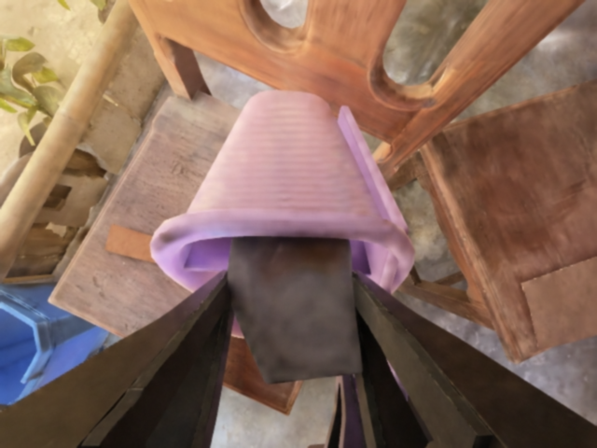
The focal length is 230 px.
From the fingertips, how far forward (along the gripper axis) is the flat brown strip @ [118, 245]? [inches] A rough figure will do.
About 9 in, forward only.
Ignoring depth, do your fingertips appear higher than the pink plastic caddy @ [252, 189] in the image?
No.
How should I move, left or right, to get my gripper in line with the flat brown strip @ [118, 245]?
That's left.
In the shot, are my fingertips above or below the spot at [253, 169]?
In the shot, the fingertips are below the spot at [253, 169].
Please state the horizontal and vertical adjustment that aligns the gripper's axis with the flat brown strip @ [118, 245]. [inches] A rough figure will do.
It's 11 in to the left and 6 in down in the gripper's frame.
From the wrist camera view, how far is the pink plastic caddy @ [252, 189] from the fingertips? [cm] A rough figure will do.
About 4 cm.
